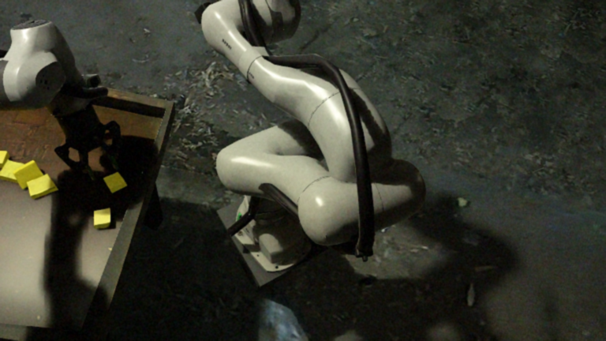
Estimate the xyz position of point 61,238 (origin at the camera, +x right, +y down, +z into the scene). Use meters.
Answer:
(-0.514, 0.145, 1.162)

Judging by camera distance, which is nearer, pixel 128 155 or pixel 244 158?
pixel 244 158

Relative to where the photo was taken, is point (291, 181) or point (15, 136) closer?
point (291, 181)

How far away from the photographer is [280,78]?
88.4cm

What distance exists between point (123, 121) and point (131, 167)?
0.138 meters

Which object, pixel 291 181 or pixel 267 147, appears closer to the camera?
pixel 291 181

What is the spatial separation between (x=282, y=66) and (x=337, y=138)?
0.162 m

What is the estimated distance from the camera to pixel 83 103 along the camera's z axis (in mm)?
1084

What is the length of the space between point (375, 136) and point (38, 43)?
24.83 inches

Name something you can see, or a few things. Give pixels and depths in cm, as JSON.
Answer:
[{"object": "yellow block", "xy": [117, 178], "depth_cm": 123.1}]

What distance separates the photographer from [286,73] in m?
0.885

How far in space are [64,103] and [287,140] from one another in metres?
0.442

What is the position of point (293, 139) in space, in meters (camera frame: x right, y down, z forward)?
(-0.020, -0.065, 1.132)

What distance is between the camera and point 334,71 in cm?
80.0

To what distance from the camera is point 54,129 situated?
1.306m

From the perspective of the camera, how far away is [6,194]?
3.939 feet

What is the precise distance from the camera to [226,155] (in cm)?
110.0

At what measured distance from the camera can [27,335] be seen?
3.319ft
